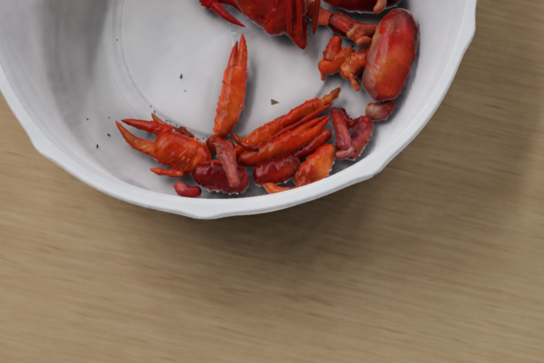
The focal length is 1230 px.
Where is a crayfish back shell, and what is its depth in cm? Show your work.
Position in the image: (381, 64)
Opposite edges: (329, 39), (409, 73)
Apparent span = √((409 − 329)² + (73 − 39)²) = 87 px
Real span ≈ 4.6 cm
Distance = focal length × real span ÷ apparent span = 1230 × 4.6 ÷ 87 = 65.0 cm
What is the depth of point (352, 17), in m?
0.655
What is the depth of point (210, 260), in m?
0.632
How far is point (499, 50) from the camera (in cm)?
65.8
